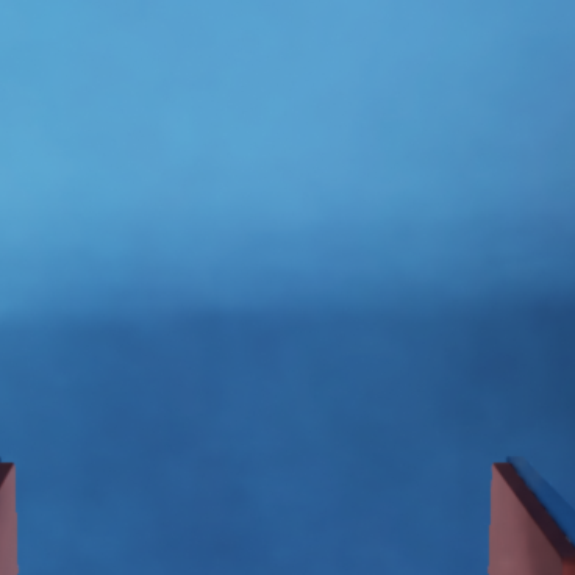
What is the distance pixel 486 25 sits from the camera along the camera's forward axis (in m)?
0.557

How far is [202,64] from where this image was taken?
0.559 metres

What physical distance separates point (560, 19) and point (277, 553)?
0.426m

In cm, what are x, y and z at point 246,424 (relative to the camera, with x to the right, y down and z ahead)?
(-2.9, 9.3, 69.1)

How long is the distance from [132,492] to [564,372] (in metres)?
0.308

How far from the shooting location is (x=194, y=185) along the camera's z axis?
597 millimetres

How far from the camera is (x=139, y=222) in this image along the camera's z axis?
608mm

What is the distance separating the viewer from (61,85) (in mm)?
561

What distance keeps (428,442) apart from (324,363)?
100 mm

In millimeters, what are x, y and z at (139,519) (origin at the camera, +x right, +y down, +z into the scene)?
(-107, 166, 730)

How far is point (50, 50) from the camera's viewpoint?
0.550 meters

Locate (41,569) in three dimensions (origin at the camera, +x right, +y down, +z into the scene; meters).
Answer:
(-0.183, 0.209, 0.750)

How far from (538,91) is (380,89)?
9.0 cm

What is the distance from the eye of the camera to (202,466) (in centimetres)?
70.8

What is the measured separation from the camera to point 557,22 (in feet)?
1.833

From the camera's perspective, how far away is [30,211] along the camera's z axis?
23.63 inches
